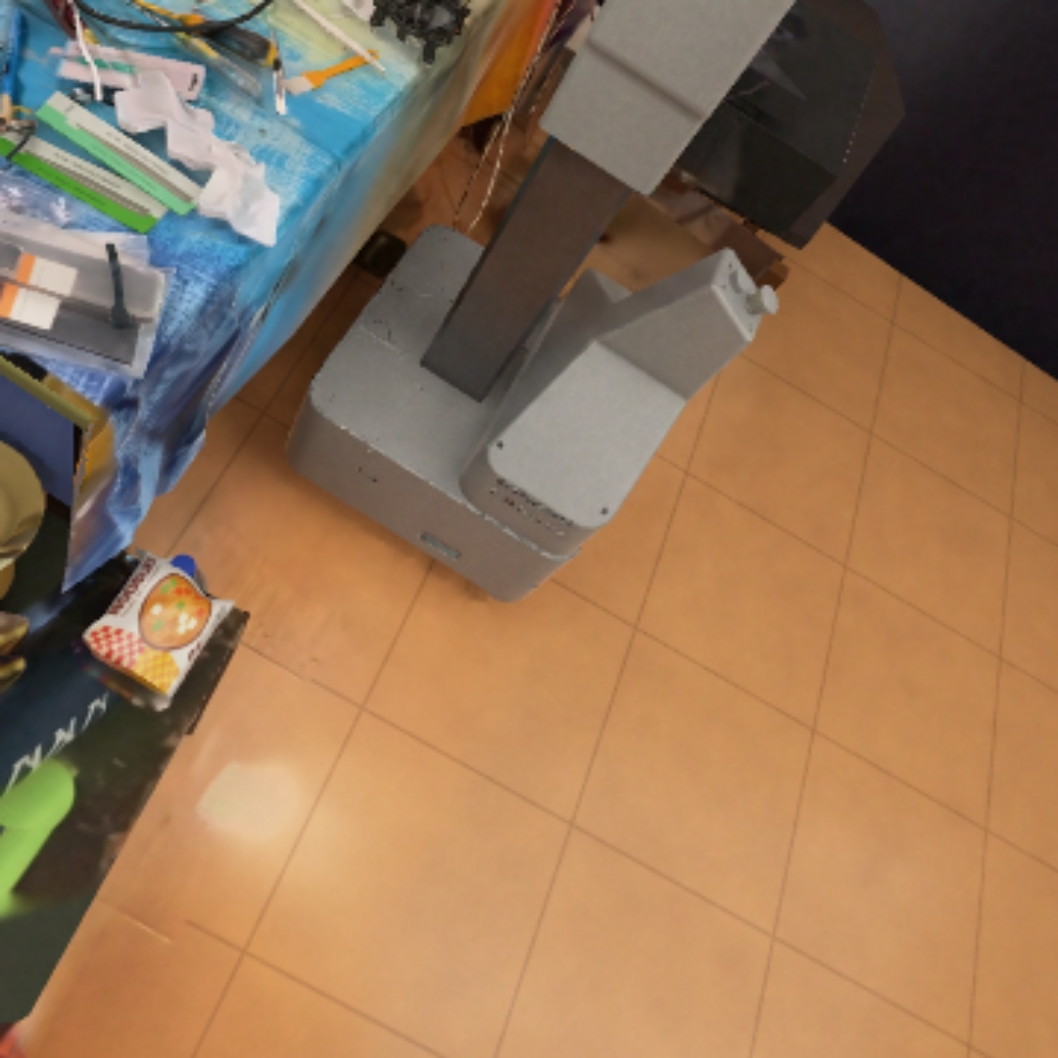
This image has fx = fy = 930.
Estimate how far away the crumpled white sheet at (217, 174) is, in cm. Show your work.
True size ≈ 19.5 cm
Edge pixels: (126, 88), (275, 229)
Size in pixels = √((275 − 126)² + (229 − 88)²) = 205 px
Depth = focal length × true size ÷ size in pixels = 930 × 19.5 ÷ 205 = 88.5 cm
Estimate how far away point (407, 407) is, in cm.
147.6
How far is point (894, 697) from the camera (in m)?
1.859
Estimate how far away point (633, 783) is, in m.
1.602
